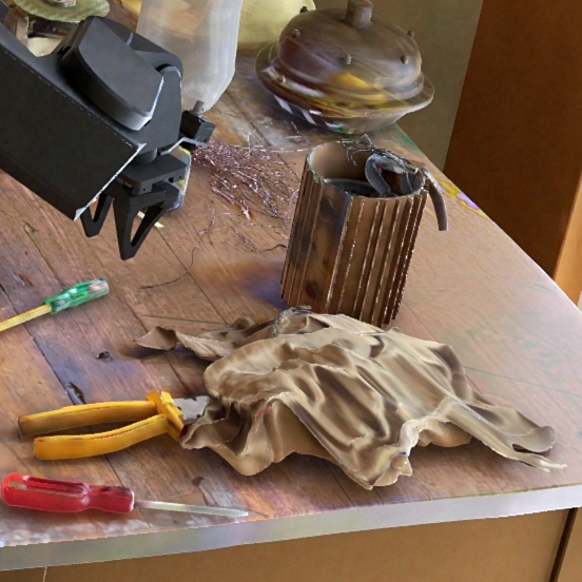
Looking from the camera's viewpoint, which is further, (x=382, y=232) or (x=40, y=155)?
(x=382, y=232)

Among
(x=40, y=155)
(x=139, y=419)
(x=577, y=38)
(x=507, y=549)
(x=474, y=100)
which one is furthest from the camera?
(x=474, y=100)

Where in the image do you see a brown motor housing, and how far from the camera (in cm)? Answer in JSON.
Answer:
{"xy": [324, 273], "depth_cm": 237.6}

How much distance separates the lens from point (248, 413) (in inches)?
84.71

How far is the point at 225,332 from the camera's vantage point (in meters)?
2.34

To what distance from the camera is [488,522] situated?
2.31 metres

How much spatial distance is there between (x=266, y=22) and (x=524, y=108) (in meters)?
0.34

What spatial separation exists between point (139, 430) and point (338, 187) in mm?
392

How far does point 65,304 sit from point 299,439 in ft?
0.97

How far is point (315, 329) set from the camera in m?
2.30

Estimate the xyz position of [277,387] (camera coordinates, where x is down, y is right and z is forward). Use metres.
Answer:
(0.083, -0.011, 2.184)

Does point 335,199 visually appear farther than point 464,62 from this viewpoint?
No

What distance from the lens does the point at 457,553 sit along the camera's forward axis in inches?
91.02

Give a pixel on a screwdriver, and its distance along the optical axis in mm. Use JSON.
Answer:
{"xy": [66, 298], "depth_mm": 2333}

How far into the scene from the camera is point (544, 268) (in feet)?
9.81

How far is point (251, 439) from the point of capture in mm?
2132

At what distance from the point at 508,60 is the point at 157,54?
914 millimetres

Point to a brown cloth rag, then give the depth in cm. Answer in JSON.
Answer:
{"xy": [367, 405], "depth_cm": 220.3}

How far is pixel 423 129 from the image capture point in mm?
3349

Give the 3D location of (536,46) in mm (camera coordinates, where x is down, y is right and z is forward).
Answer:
(-287, 288, 2988)
